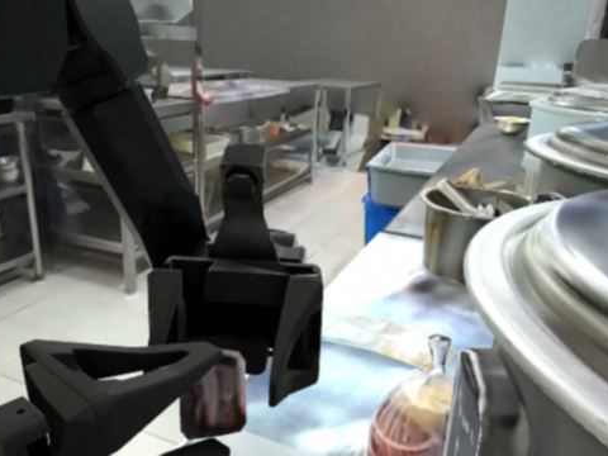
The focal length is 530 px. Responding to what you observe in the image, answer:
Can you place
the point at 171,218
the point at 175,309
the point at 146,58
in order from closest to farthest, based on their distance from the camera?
the point at 175,309, the point at 146,58, the point at 171,218

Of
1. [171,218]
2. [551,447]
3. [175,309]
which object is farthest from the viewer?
[171,218]

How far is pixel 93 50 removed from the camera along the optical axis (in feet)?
1.666

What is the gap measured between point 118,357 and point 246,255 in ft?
0.432

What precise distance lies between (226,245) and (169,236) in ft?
1.124

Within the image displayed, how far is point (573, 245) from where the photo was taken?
0.267 meters

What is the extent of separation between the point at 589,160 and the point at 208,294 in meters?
0.472

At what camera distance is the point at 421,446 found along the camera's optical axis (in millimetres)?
419

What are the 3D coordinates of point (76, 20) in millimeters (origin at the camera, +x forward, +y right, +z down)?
(488, -210, -191)

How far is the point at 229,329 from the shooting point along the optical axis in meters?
0.353

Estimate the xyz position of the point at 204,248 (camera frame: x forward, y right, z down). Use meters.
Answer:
(0.709, -0.133, 0.028)

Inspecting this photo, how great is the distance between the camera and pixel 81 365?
0.219 meters

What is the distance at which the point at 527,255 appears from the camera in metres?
0.295

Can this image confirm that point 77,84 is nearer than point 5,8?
No

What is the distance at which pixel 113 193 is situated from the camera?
0.608 metres

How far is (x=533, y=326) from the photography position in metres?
0.230

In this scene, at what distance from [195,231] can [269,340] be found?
371 millimetres

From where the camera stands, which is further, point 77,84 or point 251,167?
point 77,84

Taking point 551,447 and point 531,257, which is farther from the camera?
point 531,257

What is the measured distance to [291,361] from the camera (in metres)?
0.316

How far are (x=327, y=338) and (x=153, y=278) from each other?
0.396m

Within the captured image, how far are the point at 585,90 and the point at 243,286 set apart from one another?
0.932 m

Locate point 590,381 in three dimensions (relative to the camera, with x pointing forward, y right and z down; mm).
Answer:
(193, 102, 55)
